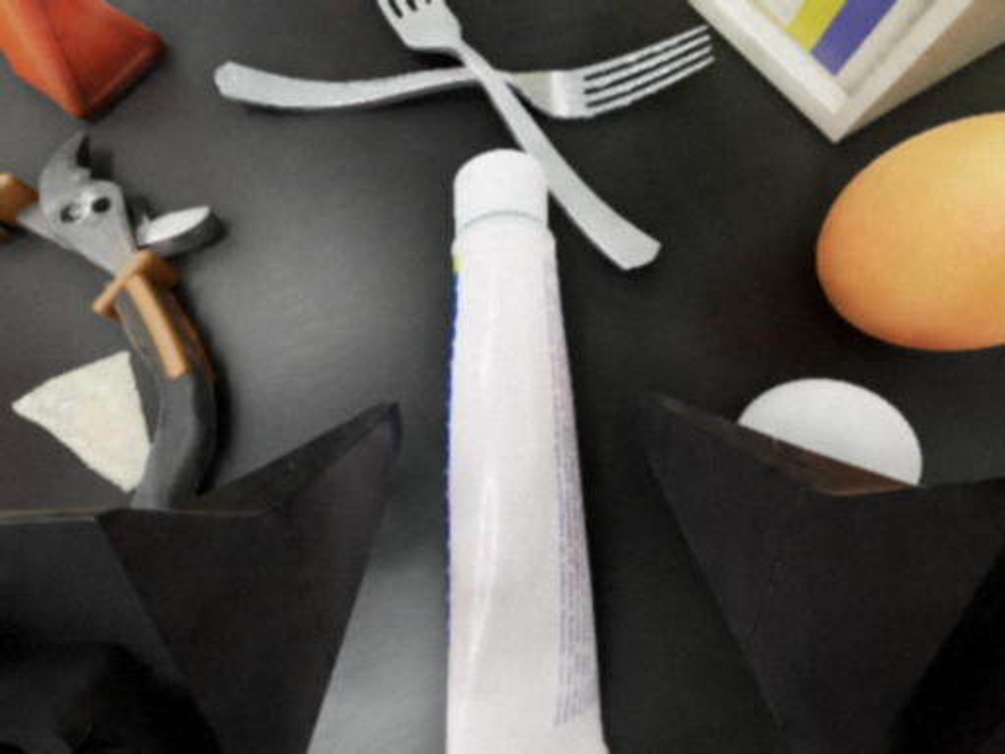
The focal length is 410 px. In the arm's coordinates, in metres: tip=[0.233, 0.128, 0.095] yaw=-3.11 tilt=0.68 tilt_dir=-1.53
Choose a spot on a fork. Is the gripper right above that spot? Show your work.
Fork: pixel (568, 195)
Going straight down, the gripper lands at: (517, 429)
Offset right in the image ≈ 0.024 m
Offset up in the image ≈ 0.086 m
Image right, in the arm's axes = (cos(yaw), sin(yaw)) = (cos(-3.11), sin(-3.11)) = (-1.000, -0.032)
Image up, in the arm's axes = (-sin(yaw), cos(yaw)) = (0.032, -1.000)
Move = offset right × image right + offset up × image up = 0.024 × (-1.000, -0.032) + 0.086 × (0.032, -1.000) = (-0.021, -0.087) m
Goal = tip + move = (0.233, 0.128) + (-0.021, -0.087) = (0.212, 0.041) m
Length of the move = √((-0.021)² + (-0.087)²) = 0.089 m
Lined up (within 0.02 m)? 0.089 ≥ 0.02, so no
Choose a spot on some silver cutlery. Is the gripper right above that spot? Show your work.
Silver cutlery: pixel (548, 97)
Going straight down, the gripper lands at: (517, 429)
Offset right in the image ≈ 0.019 m
Offset up in the image ≈ 0.133 m
Image right, in the arm's axes = (cos(yaw), sin(yaw)) = (cos(-3.11), sin(-3.11)) = (-1.000, -0.032)
Image up, in the arm's axes = (-sin(yaw), cos(yaw)) = (0.032, -1.000)
Move = offset right × image right + offset up × image up = 0.019 × (-1.000, -0.032) + 0.133 × (0.032, -1.000) = (-0.015, -0.134) m
Goal = tip + move = (0.233, 0.128) + (-0.015, -0.134) = (0.218, -0.006) m
Length of the move = √((-0.015)² + (-0.134)²) = 0.135 m
Lined up (within 0.02 m)? 0.135 ≥ 0.02, so no
